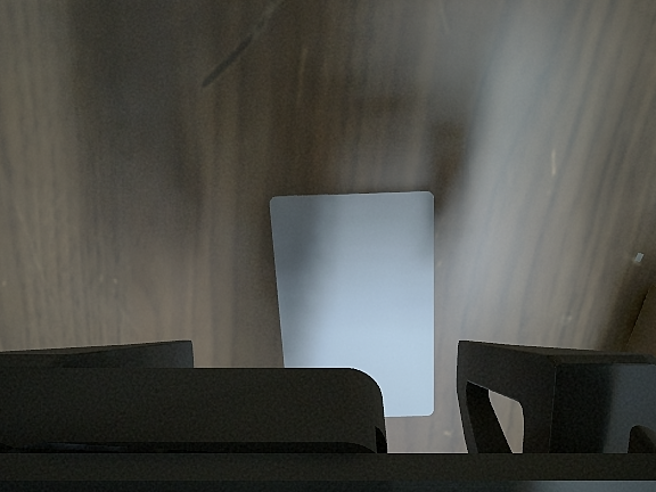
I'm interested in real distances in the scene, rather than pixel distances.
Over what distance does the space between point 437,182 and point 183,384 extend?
0.137m

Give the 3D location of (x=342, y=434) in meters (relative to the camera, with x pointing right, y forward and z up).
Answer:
(0.002, 0.086, -0.024)

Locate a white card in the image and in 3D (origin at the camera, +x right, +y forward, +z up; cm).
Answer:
(354, 277), at (0.9, 23.1, -1.1)

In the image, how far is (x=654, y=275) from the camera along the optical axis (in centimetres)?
22.7

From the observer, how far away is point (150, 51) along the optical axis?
0.688 ft

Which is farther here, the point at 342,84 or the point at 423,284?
the point at 423,284

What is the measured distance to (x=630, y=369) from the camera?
105mm

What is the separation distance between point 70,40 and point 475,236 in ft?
0.470

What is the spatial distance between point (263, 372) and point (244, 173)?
127mm

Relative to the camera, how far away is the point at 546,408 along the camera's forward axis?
110 mm

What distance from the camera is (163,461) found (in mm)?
83

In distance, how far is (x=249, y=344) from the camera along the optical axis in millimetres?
245

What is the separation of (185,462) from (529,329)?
0.584ft

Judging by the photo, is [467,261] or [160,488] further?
[467,261]

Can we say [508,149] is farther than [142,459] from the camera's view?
Yes

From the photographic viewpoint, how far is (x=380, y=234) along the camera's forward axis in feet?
0.737

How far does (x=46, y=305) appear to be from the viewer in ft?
0.798

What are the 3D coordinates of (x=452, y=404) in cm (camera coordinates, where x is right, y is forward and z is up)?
(4.7, 25.0, -5.9)
